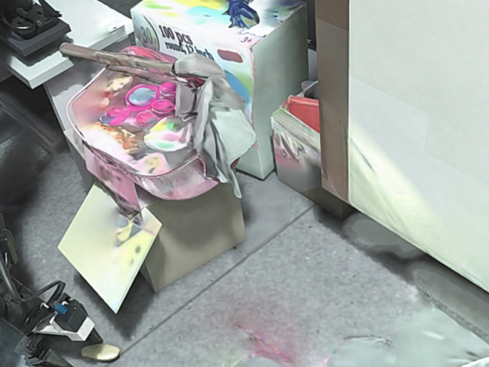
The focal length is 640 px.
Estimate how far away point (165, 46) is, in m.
1.09
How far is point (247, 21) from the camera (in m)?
1.03
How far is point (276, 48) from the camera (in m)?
1.04
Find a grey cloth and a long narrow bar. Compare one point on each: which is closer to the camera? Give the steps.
Grey cloth: pixel (230, 130), depth ≈ 88.9 cm
Long narrow bar: pixel (149, 65), depth ≈ 99.7 cm
Comparison: 88.9 < 99.7
Closer to the camera: grey cloth
